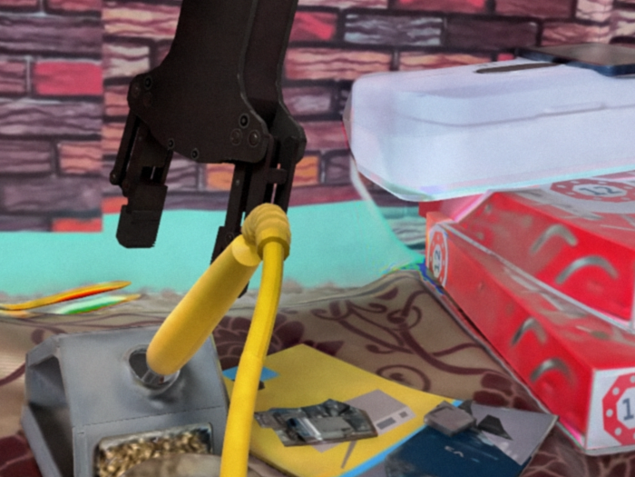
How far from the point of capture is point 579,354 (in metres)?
0.478

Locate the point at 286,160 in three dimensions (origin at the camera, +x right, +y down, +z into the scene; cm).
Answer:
(-1.3, -3.2, 35.0)

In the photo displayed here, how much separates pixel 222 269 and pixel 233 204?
0.342 feet

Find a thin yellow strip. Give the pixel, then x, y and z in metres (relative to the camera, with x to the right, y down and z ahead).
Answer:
(94, 289), at (-0.160, 0.037, 0.617)

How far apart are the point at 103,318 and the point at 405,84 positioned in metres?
0.277

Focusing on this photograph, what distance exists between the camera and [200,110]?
1.164 feet

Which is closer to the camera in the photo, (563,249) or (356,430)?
(356,430)

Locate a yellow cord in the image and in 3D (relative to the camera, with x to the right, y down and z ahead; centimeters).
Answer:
(274, 247), at (-1.0, 0.2, 19.6)

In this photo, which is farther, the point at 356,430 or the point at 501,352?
the point at 501,352

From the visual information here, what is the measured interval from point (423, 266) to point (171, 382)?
411 mm

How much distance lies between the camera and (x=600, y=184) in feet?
2.113

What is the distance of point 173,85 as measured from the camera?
14.41 inches

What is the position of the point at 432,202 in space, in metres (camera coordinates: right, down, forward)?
(0.093, -0.029, 0.692)

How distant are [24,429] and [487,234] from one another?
0.347m

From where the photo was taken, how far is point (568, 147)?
0.616 meters

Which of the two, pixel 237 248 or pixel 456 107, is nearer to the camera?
pixel 237 248

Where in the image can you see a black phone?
(599,58)

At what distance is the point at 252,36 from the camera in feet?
1.119

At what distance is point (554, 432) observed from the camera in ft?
1.566

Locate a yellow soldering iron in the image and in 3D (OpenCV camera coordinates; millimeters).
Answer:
(183, 344), at (-47, 37, 302)

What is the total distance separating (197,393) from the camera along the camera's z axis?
382mm

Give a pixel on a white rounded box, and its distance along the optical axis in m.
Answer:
(512, 149), 0.604 m

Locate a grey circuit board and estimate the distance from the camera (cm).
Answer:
(318, 419), 46.2 cm
